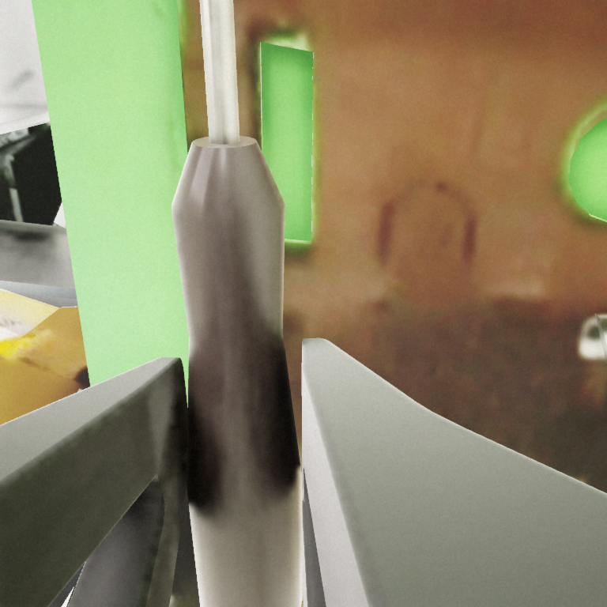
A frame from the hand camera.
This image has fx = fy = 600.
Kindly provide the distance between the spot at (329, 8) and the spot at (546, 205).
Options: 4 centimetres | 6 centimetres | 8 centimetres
6 centimetres
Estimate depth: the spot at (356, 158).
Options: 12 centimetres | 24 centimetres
12 centimetres
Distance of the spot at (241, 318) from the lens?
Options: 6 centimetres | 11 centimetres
6 centimetres
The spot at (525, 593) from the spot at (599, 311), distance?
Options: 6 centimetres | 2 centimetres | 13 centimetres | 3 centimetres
13 centimetres
